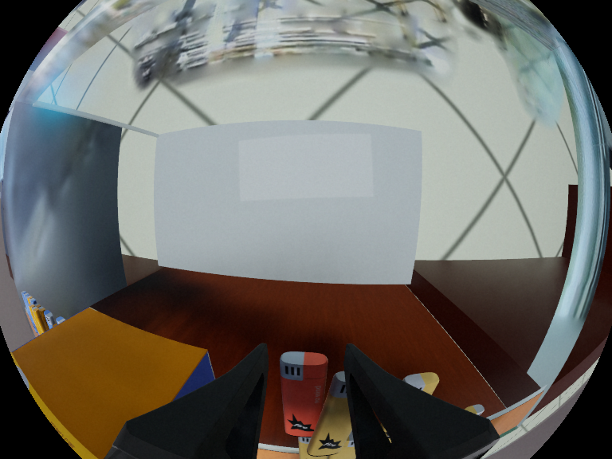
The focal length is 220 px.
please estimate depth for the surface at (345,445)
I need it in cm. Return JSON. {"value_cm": 10.7}
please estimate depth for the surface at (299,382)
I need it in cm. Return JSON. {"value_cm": 9.7}
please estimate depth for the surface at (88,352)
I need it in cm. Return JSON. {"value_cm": 7.2}
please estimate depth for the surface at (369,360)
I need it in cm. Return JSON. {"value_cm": 7.2}
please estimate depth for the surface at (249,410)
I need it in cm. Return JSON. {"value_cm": 6.7}
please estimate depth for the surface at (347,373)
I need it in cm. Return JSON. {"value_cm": 8.5}
